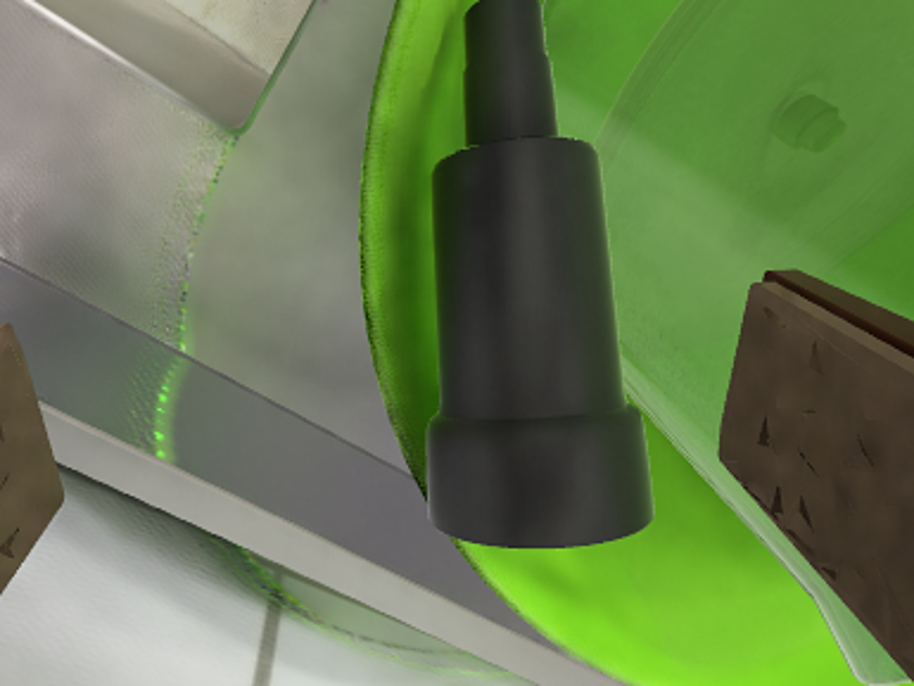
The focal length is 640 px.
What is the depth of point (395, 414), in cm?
14.8
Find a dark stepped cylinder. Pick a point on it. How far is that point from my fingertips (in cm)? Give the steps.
Where the fingertips would meet: at (392, 394), depth ≈ 7.1 cm
Dark stepped cylinder: at (551, 357), depth ≈ 12.3 cm
Ahead = object depth − fingertip depth = 12.3 − 7.1 = 5.2 cm
Right of the fingertips ≈ 2.9 cm
Down from the fingertips ≈ -0.3 cm
Total distance = √(ahead² + right² + down²) = √(5.2² + 2.9² + (-0.3)²) = 6.0 cm
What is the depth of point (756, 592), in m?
0.218
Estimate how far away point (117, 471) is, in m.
0.218
